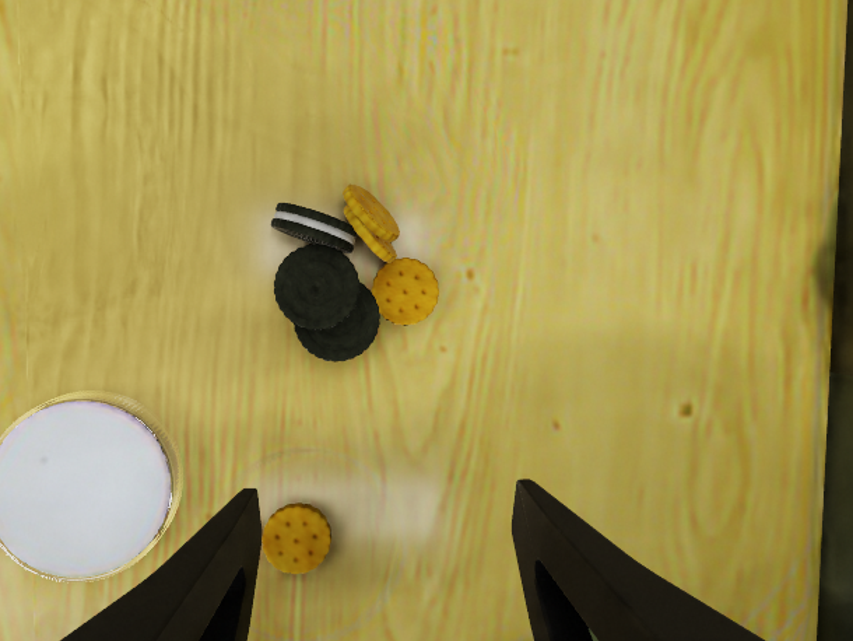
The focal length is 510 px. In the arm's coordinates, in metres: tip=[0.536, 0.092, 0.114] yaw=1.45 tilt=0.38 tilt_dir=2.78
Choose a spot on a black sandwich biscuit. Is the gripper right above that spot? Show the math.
Black sandwich biscuit: pixel (302, 291)
Spot straight below the gripper: (349, 377)
Gap right in the picture ≈ -0.023 m
Gap up in the picture ≈ 0.045 m
Picture right, in the arm's axes = (cos(yaw), sin(yaw)) = (cos(1.45), sin(1.45)) = (0.121, 0.993)
Picture up, in the arm's axes = (-sin(yaw), cos(yaw)) = (-0.993, 0.121)
Move = gap right · picture right + gap up · picture up = -0.023 · (0.121, 0.993) + 0.045 · (-0.993, 0.121) = (-0.047, -0.017) m
Target = tip + move = (0.536, 0.092) + (-0.047, -0.017) = (0.489, 0.075) m
Distance to move = √((-0.047)² + (-0.017)²) = 0.050 m
Lined up (within 0.02 m)? 0.050 ≥ 0.02, so no
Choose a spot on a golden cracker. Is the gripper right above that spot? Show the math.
Golden cracker: pixel (304, 533)
Spot straight below the gripper: (349, 377)
Gap right in the picture ≈ -0.024 m
Gap up in the picture ≈ -0.076 m
Picture right, in the arm's axes = (cos(yaw), sin(yaw)) = (cos(1.45), sin(1.45)) = (0.121, 0.993)
Picture up, in the arm's axes = (-sin(yaw), cos(yaw)) = (-0.993, 0.121)
Move = gap right · picture right + gap up · picture up = -0.024 · (0.121, 0.993) + (-0.076) · (-0.993, 0.121) = (0.073, -0.033) m
Target = tip + move = (0.536, 0.092) + (0.073, -0.033) = (0.609, 0.059) m
Distance to move = √(0.073² + (-0.033)²) = 0.080 m
Lined up (within 0.02 m)? 0.080 ≥ 0.02, so no
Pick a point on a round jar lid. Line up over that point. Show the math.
Round jar lid: pixel (95, 512)
Spot straight below the gripper: (349, 377)
Gap right in the picture ≈ -0.120 m
Gap up in the picture ≈ -0.058 m
Picture right, in the arm's axes = (cos(yaw), sin(yaw)) = (cos(1.45), sin(1.45)) = (0.121, 0.993)
Picture up, in the arm's axes = (-sin(yaw), cos(yaw)) = (-0.993, 0.121)
Move = gap right · picture right + gap up · picture up = -0.120 · (0.121, 0.993) + (-0.058) · (-0.993, 0.121) = (0.043, -0.126) m
Target = tip + move = (0.536, 0.092) + (0.043, -0.126) = (0.579, -0.034) m
Distance to move = √(0.043² + (-0.126)²) = 0.133 m
Lined up already (within 0.02 m)? 0.133 ≥ 0.02, so no
